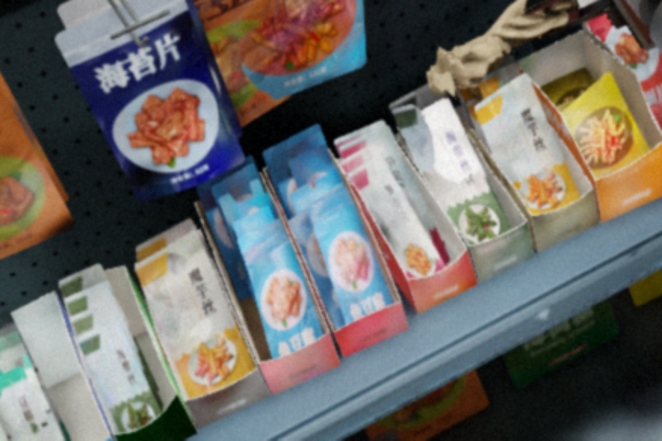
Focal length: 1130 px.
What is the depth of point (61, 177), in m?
1.17
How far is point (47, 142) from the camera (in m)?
1.15
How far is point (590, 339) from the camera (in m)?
1.47
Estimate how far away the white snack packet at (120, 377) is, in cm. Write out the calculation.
Physical size ≈ 4.4 cm
Edges: (99, 388), (140, 368)
Apparent size = √((140 - 99)² + (388 - 368)²) = 46 px
Distance = focal length × physical size / apparent size = 1130 × 4.4 / 46 = 108.1 cm
